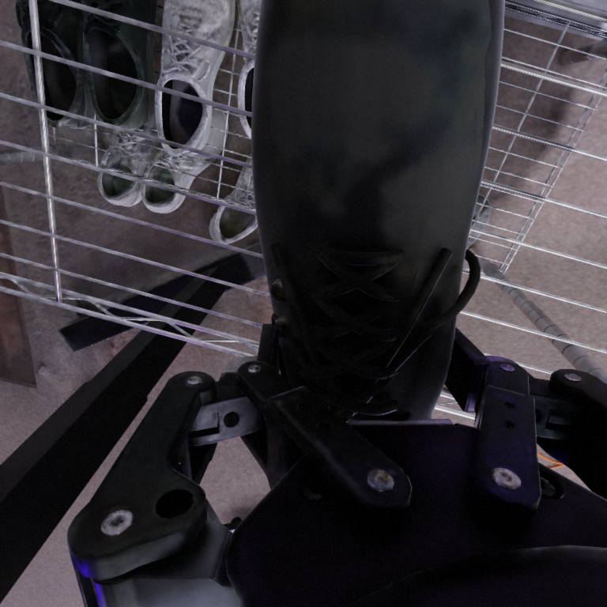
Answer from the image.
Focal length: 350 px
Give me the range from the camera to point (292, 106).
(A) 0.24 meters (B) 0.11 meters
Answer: B
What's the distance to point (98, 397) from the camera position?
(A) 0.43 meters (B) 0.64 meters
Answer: A
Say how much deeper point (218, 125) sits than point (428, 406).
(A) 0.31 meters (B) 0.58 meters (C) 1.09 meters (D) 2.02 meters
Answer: B
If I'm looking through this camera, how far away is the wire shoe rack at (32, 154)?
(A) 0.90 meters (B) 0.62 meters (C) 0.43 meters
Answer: B
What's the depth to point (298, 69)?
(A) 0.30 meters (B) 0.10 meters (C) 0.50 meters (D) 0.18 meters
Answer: B
